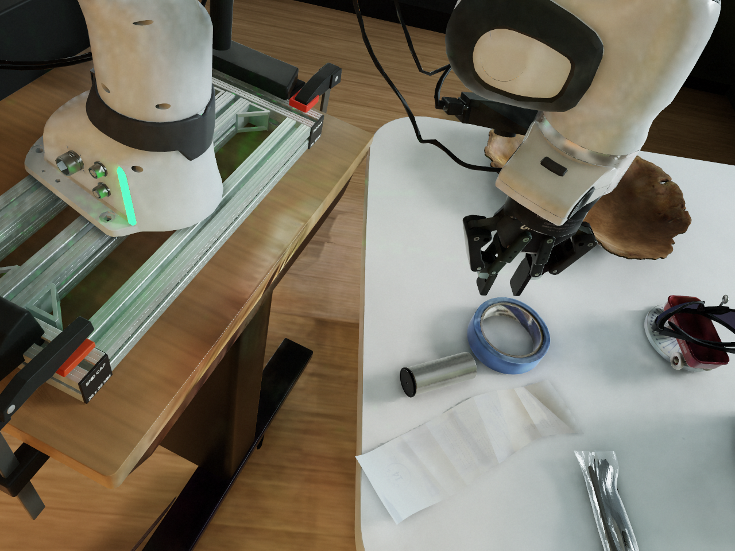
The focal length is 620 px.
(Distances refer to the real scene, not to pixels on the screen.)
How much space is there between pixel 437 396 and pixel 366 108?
1.704m

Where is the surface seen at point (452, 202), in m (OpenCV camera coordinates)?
(0.125, -0.108, 0.906)

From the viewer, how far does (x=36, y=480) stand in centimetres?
122.9

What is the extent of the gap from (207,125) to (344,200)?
1286 mm

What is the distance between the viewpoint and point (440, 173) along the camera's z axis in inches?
37.10

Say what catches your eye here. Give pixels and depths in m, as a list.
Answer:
- wrapped black utensil (604,480): 0.649 m
- white paper strip (491,422): 0.686 m
- blue tape ring (477,335): 0.731 m
- silver cylindrical container (453,373): 0.686 m

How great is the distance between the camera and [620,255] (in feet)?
2.719

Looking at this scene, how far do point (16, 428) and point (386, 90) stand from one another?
198.4cm

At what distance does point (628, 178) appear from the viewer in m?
0.965

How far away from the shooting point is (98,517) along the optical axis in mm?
1207

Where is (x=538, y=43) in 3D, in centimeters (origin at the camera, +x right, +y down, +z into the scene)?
(11.7, -15.8, 42.0)

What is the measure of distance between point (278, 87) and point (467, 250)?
425mm

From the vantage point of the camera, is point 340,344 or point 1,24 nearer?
point 1,24

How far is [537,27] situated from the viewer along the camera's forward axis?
415 mm

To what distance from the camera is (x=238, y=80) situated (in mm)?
903

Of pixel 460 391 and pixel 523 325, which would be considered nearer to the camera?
pixel 460 391

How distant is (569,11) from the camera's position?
16.40 inches

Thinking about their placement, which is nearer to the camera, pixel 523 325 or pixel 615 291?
pixel 523 325
